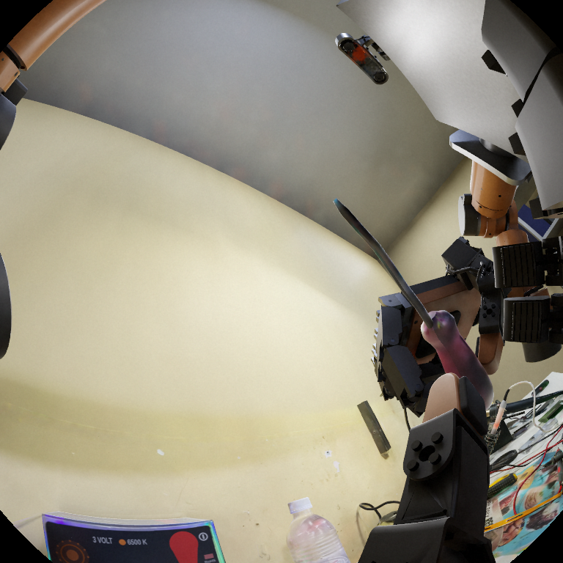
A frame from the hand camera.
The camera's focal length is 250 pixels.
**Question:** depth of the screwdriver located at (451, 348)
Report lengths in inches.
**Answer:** The depth is 5.5 in.

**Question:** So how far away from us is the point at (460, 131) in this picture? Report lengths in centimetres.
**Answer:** 40.3 cm, roughly.

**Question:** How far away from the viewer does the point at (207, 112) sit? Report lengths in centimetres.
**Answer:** Approximately 123.9 cm.

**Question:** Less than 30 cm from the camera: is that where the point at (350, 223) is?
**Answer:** Yes

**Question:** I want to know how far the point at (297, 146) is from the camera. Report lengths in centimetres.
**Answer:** 156.7 cm.

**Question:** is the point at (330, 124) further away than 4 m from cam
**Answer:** No

